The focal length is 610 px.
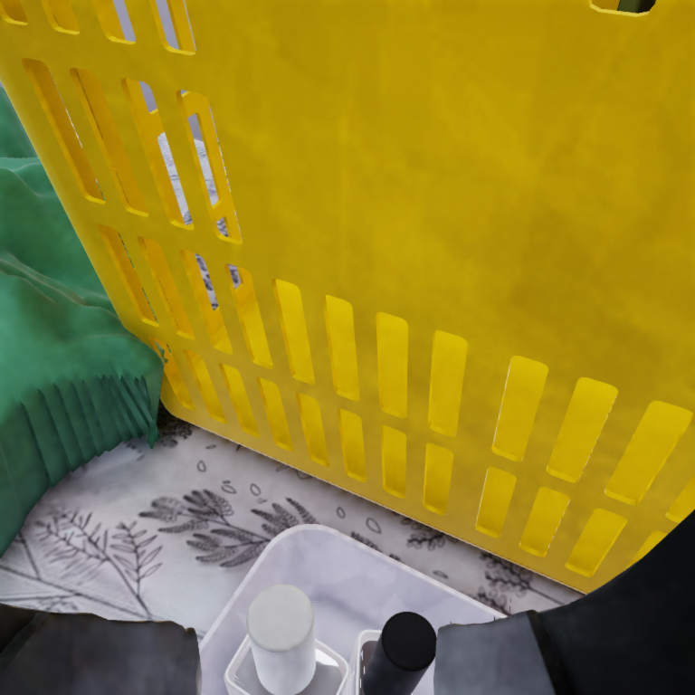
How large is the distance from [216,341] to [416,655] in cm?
18.6

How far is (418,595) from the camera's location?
176mm

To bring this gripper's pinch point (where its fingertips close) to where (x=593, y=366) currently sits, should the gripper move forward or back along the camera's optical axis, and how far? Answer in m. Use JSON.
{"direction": "forward", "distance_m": 0.033}

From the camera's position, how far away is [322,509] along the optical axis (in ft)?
0.753

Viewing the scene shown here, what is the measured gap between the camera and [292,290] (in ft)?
1.021

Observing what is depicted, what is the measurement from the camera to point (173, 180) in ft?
1.335

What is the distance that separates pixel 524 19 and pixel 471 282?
0.173 feet

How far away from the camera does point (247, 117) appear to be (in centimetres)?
12.8

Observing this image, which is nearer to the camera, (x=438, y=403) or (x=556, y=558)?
(x=556, y=558)

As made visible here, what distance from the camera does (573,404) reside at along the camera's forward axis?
25.7 cm

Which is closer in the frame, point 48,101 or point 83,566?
point 48,101

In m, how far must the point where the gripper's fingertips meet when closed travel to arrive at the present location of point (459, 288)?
0.073

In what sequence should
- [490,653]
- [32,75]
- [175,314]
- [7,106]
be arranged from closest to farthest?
[490,653], [32,75], [175,314], [7,106]

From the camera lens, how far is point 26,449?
203 mm

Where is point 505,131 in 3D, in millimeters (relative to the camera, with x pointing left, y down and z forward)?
(-27, -37, 105)

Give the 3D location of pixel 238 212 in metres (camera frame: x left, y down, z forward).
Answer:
(0.027, -0.033, 0.149)

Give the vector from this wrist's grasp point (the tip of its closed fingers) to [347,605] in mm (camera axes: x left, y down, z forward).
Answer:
(-6, 42, 101)

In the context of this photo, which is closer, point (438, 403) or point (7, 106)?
point (438, 403)

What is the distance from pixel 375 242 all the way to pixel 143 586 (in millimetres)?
150

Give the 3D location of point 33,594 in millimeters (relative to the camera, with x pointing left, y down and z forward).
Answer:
(107, 84, 207)

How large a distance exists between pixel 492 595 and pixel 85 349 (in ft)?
0.524

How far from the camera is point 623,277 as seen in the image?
113mm

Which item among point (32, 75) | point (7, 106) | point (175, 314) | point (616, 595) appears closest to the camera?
point (616, 595)

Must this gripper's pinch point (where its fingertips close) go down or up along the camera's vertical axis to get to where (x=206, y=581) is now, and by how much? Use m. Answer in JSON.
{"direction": "down", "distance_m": 0.038}

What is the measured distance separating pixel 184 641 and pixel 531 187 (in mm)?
96

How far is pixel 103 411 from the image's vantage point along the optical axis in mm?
222

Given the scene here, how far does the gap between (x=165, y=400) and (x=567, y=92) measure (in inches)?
7.60
